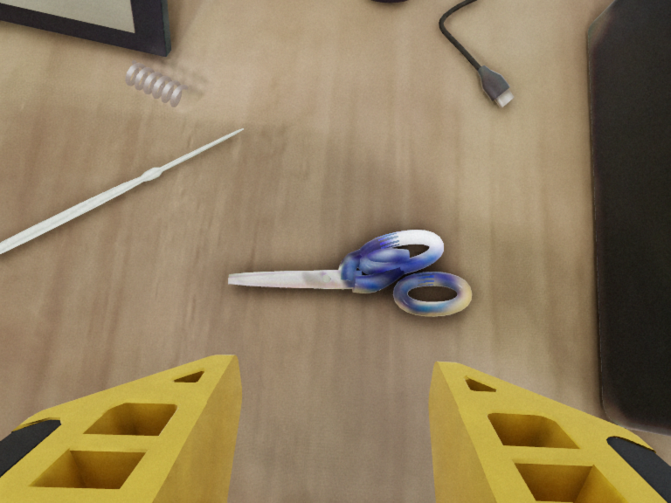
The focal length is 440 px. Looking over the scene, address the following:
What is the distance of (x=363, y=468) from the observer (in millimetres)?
229

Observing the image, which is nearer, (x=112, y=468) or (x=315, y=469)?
(x=112, y=468)

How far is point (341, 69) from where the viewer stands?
284 millimetres

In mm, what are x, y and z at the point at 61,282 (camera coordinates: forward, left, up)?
(231, 142, -16)

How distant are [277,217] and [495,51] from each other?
0.191 m

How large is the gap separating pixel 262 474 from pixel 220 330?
75 millimetres

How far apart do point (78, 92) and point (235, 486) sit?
9.21 inches

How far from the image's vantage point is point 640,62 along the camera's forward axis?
261mm

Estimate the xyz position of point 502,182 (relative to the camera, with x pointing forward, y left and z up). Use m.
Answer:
(0.280, -0.106, 0.043)

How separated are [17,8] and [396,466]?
12.85 inches

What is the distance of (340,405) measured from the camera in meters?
0.235

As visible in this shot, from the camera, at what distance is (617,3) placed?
0.288 m

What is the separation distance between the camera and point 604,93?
28.8cm

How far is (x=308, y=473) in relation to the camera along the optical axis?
0.225 metres

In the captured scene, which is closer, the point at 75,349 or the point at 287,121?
the point at 75,349

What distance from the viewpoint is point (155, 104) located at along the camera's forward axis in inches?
10.30

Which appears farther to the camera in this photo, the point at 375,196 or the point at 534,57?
the point at 534,57
